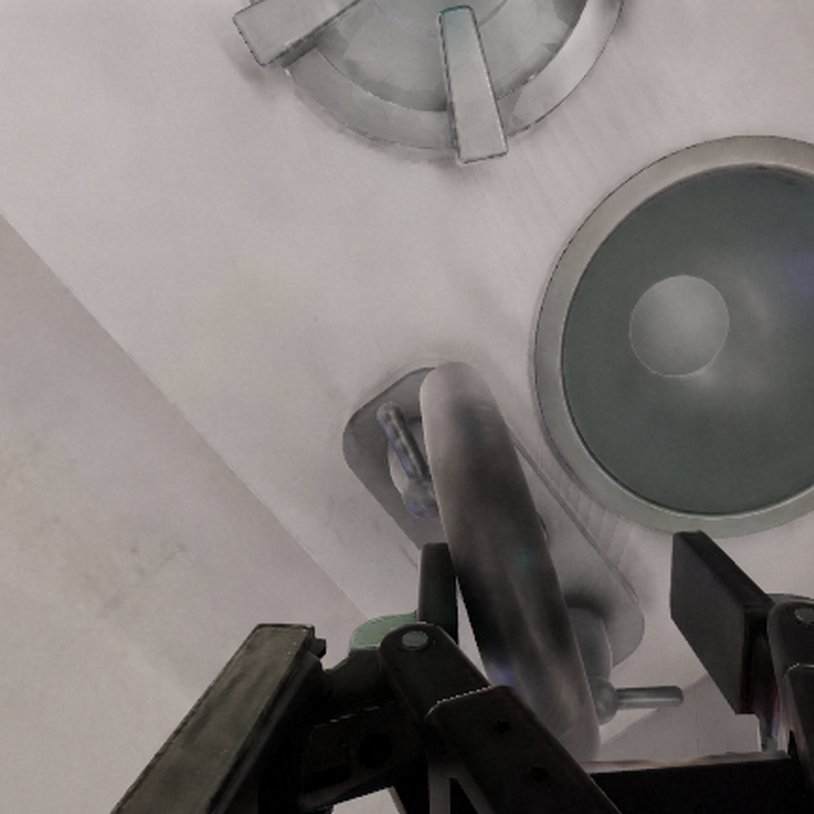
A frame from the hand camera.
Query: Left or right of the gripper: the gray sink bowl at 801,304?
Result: Looks like right.
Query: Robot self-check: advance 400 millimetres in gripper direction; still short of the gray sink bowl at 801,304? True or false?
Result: False
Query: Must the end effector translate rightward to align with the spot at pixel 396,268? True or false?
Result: False
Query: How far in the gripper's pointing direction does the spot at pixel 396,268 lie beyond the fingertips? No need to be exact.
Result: The spot at pixel 396,268 is 0.13 metres ahead.
